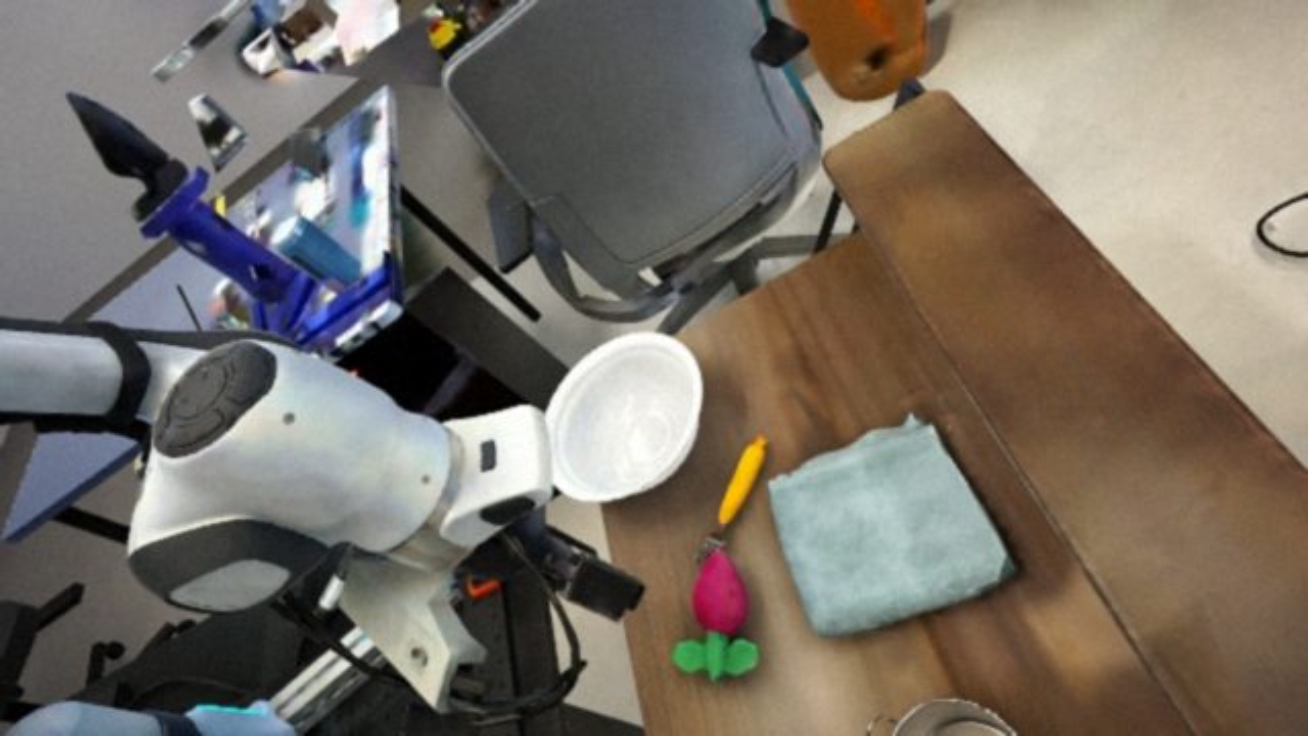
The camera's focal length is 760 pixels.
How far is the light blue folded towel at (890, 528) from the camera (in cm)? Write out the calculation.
Physical size ≈ 17.5 cm
Edge pixels: (791, 574), (972, 491)
Apparent size = sqrt((972 - 791)^2 + (574 - 491)^2) = 199 px
Distance = focal length * physical size / apparent size = 760 * 17.5 / 199 = 66.8 cm
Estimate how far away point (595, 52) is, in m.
1.092
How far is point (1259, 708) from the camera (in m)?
0.416
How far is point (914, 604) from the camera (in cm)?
63.7
